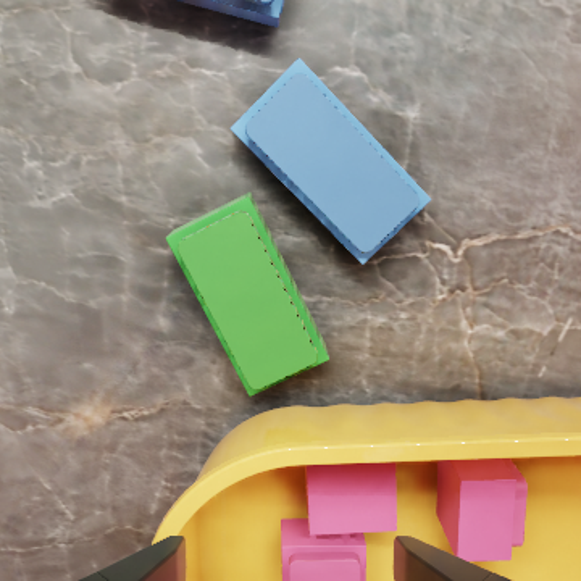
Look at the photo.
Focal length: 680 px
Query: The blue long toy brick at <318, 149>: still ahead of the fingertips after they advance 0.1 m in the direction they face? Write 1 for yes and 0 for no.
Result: 0
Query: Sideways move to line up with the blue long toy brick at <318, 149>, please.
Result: Something like 0.011 m right.
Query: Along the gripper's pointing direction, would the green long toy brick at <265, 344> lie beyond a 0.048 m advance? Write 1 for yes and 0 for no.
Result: 1
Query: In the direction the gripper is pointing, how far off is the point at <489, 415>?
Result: About 0.068 m along the axis.
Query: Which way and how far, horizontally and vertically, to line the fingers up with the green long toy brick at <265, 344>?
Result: 0.006 m left and 0.030 m up, then it's aligned.
